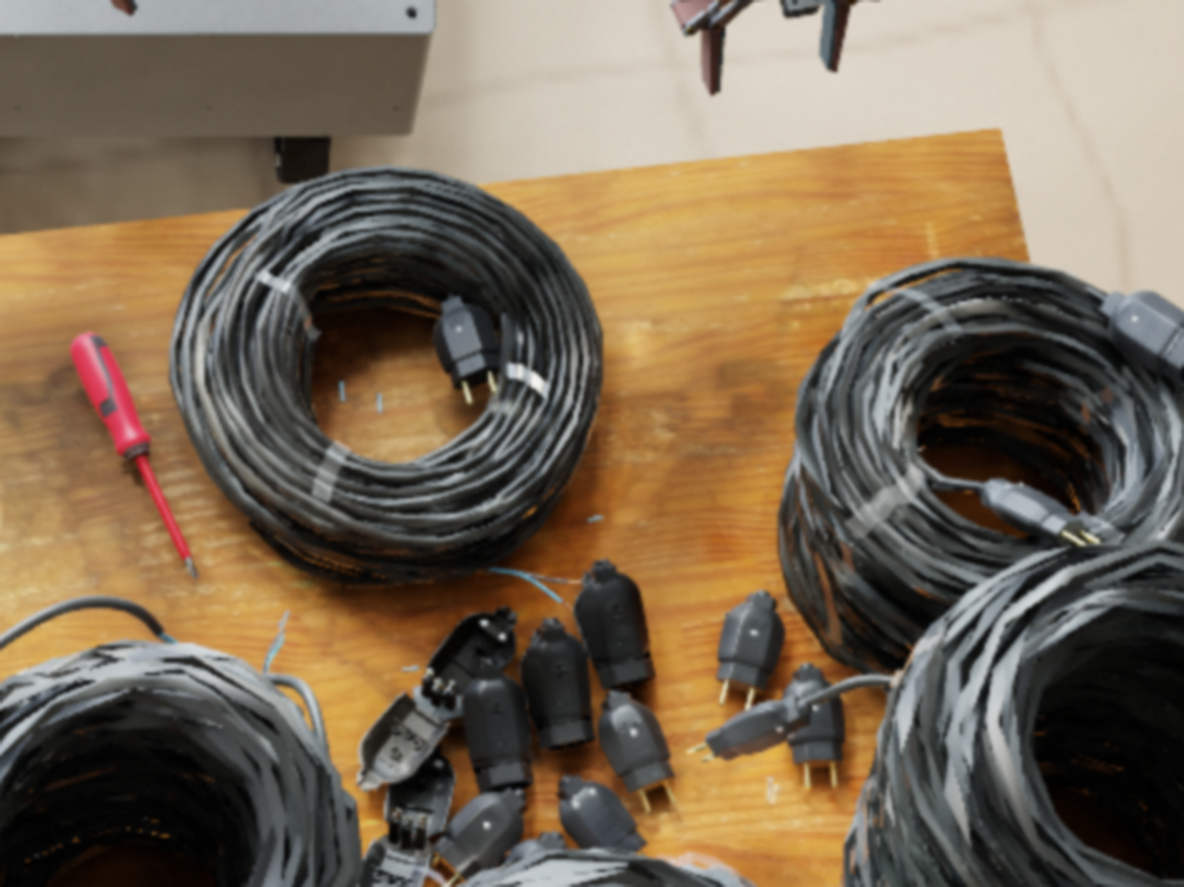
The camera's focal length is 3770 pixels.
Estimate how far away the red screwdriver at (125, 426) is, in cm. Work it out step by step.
Physical size ≈ 18.7 cm
Endpoints: (79, 334), (194, 562)
Size in pixels = √((194 − 79)² + (562 − 334)²) = 255 px
Distance from the camera = focal length × physical size / size in pixels = 3770 × 18.7 / 255 = 276.5 cm
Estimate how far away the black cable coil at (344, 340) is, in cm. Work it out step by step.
Physical size ≈ 31.1 cm
Endpoints: (209, 250), (567, 488)
Size in pixels = √((567 − 209)² + (488 − 250)²) = 430 px
Distance from the camera = focal length × physical size / size in pixels = 3770 × 31.1 / 430 = 272.7 cm
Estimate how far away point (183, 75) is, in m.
3.32
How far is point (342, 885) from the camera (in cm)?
225.2
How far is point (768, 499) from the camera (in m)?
2.73
